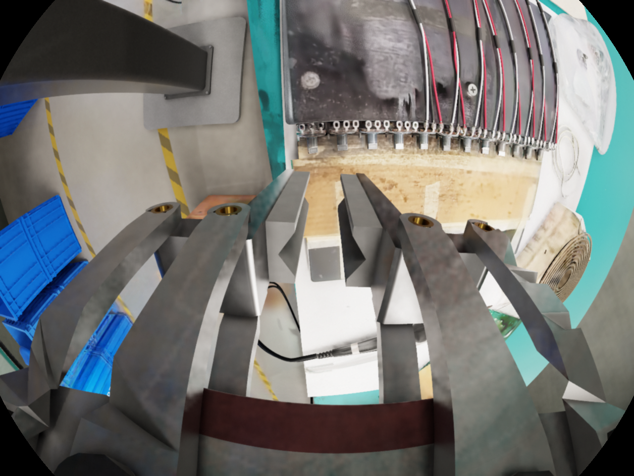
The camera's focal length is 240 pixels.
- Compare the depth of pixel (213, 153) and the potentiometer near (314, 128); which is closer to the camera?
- the potentiometer near (314, 128)
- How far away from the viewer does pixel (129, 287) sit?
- roughly 115.4 centimeters
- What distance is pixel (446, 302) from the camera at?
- roughly 2.7 centimeters
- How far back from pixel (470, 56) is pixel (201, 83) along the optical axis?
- roughly 56.2 centimeters
